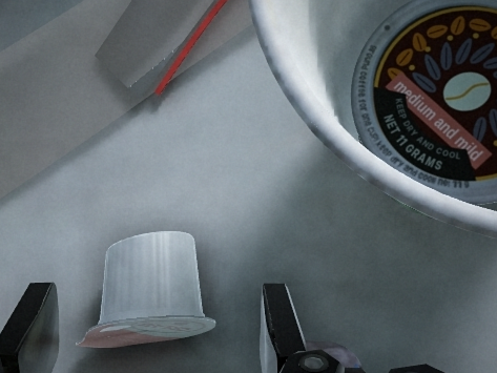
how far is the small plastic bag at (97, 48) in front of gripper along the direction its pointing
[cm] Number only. 6.2
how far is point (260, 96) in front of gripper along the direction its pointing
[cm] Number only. 4.6
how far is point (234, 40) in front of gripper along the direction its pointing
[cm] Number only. 5.7
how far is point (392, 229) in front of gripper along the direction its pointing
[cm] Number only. 1.9
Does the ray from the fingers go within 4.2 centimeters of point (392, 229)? No.
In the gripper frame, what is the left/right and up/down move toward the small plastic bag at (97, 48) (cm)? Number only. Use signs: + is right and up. [-2.4, 6.5]
